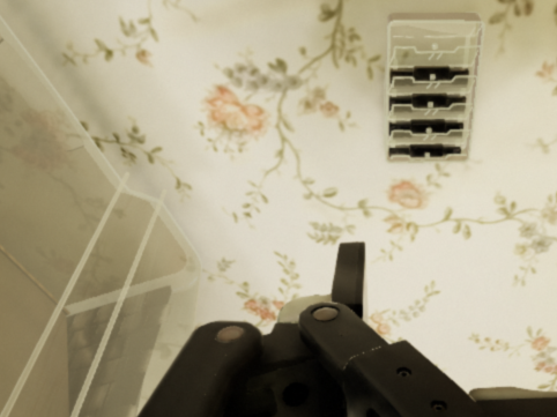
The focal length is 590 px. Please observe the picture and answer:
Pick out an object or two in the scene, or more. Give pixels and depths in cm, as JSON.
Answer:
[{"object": "razor cartridge pack", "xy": [436, 104], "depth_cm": 29.2}]

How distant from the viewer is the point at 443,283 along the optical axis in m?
0.377

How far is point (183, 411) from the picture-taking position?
9.5 centimetres

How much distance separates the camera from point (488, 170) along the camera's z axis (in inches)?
12.60

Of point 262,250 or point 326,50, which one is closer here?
point 326,50

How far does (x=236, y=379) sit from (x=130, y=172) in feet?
0.912

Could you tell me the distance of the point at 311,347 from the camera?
0.113m

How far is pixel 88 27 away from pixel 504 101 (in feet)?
0.691

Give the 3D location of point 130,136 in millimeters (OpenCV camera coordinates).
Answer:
(-78, -38, 343)

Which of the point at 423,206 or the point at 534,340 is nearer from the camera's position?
the point at 423,206

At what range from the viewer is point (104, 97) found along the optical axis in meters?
0.331

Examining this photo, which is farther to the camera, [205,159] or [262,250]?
[262,250]

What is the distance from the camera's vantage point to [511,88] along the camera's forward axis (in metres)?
0.292

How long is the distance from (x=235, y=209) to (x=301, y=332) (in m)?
0.251

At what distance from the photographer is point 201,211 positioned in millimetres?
371

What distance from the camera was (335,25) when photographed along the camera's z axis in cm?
28.7

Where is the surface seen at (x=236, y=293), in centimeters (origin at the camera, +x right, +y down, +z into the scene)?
(-2.7, 5.9, 40.8)

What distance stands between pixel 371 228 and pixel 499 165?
86 mm
